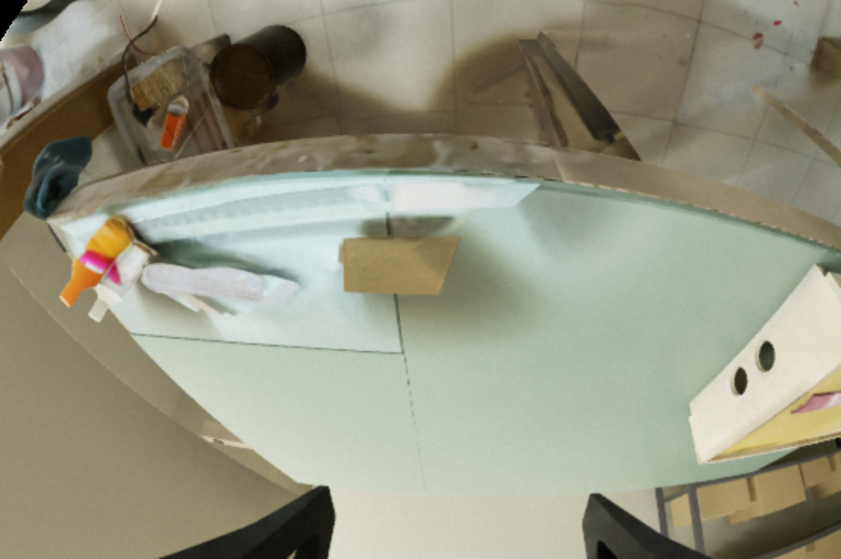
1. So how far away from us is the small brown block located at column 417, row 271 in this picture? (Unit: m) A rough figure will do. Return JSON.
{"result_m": 0.21}
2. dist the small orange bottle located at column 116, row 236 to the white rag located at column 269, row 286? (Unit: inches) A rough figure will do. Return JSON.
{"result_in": 4}
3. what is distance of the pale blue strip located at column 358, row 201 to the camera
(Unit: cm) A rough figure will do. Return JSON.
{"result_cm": 17}
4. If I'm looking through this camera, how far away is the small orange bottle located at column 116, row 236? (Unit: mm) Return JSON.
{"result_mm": 157}
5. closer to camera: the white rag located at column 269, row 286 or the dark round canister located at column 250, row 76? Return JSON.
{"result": "white rag"}
